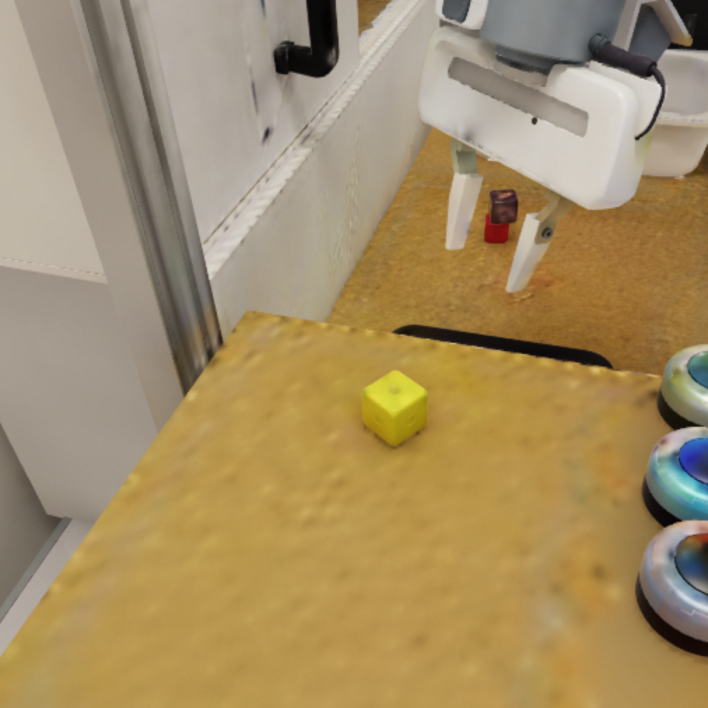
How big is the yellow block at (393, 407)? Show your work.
Real size ≈ 5.3 cm
Endpoints: (366, 426), (423, 388)
Size in the image = √((423 - 366)² + (426 - 388)²) = 69 px
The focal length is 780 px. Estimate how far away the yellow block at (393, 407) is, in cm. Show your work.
Depth = focal length · real size / size in the image = 780 · 5.3 / 69 = 59.9 cm
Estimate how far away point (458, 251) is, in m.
1.117
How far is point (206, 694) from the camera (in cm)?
44.5
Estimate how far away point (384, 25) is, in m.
1.147
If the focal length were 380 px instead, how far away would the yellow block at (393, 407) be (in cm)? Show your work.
Depth = focal length · real size / size in the image = 380 · 5.3 / 69 = 29.2 cm
